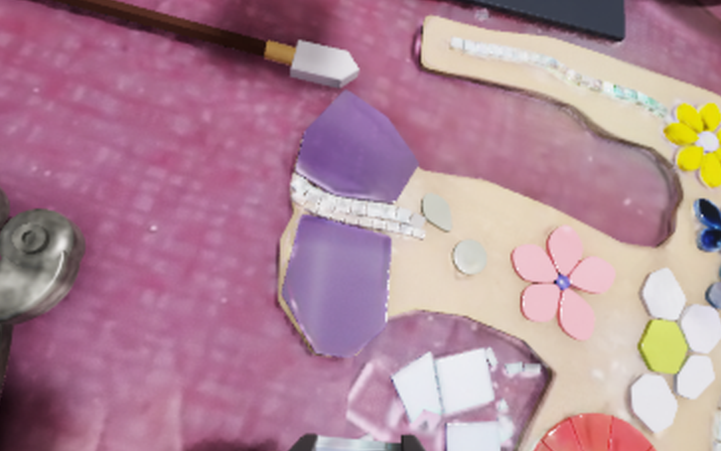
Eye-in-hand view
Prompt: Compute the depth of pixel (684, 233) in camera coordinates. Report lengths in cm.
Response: 21.2

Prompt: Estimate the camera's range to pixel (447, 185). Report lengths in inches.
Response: 7.8

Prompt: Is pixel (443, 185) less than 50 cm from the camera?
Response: yes

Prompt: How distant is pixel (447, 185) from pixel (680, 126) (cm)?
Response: 11.8

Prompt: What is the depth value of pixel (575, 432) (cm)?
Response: 18.0

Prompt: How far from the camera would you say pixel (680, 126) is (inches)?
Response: 8.8

